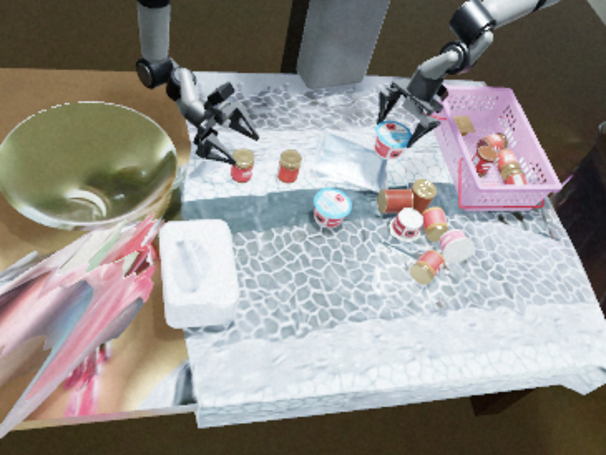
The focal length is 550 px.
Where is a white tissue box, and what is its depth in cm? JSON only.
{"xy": [213, 291], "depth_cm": 94.4}
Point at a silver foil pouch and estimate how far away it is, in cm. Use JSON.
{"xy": [346, 165], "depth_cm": 124.5}
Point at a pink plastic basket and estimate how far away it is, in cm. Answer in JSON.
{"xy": [467, 196], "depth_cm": 125.2}
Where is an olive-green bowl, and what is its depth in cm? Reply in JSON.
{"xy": [117, 166], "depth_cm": 116.8}
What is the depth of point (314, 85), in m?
1.364
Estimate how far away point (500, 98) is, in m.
1.401
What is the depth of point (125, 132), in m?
1.195
